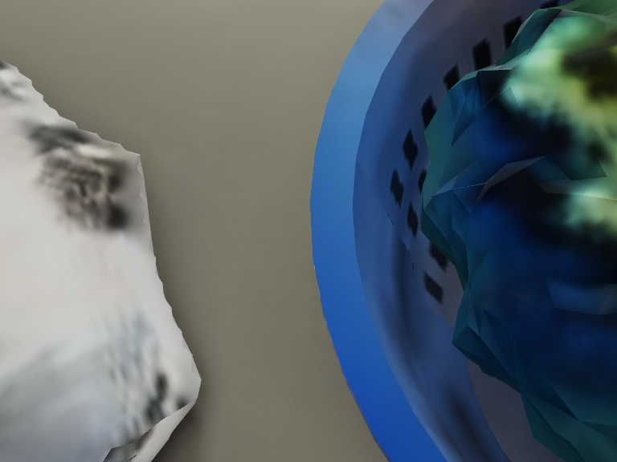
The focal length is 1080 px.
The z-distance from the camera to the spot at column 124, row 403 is 0.277 m.
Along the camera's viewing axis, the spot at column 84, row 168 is 0.299 m out.
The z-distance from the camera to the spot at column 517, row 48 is 0.259 m.
